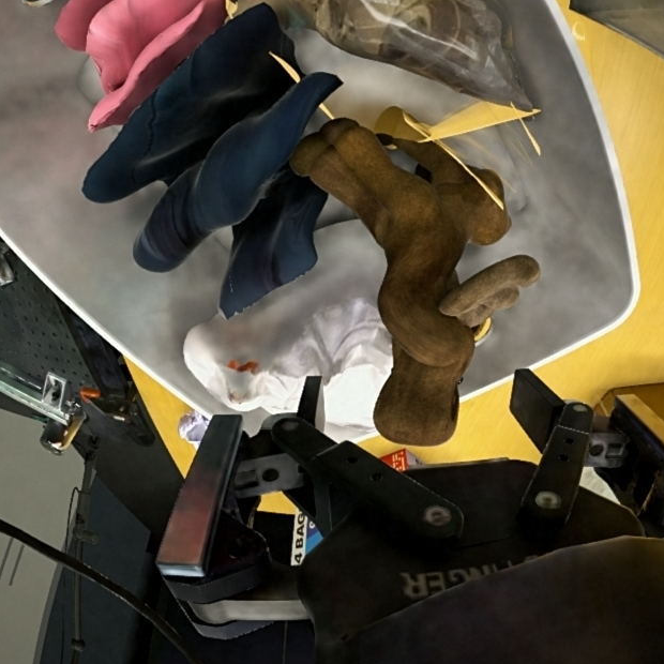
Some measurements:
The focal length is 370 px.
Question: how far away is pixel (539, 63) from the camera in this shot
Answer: 12 centimeters.

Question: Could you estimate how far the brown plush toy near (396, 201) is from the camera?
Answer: 19 centimeters.

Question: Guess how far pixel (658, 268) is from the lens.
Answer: 31 centimeters.

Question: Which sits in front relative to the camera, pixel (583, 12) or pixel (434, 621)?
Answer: Pixel (434, 621).

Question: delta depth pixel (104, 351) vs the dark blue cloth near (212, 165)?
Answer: 28 centimeters.

